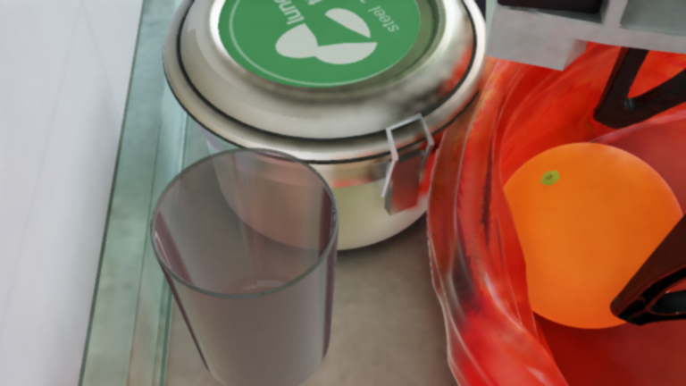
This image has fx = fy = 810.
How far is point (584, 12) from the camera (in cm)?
22.9
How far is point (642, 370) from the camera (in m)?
0.34
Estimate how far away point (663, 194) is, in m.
0.31
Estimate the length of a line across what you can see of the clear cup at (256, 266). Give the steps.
Physical size ≈ 6.0 cm
Edges: (160, 266), (335, 266)
Apparent size = 335 − 160 = 175 px
